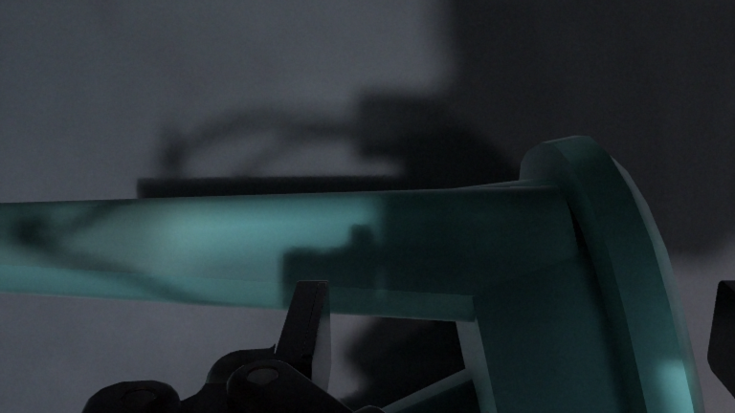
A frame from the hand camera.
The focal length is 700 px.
Depth to the point at x=649, y=151, please. Answer in a sentence.
=> The range from the camera to the point at x=649, y=151 is 427 millimeters.
Find the distance between the point at x=571, y=133 and the camera. Answer in a sentence.
=> From the lens, the point at x=571, y=133 is about 432 millimeters away.
I need to know which is nearer the camera, the point at x=651, y=252 or the point at x=578, y=43. Answer in a sentence.
=> Between the point at x=578, y=43 and the point at x=651, y=252, the nearer to the camera turns out to be the point at x=651, y=252.
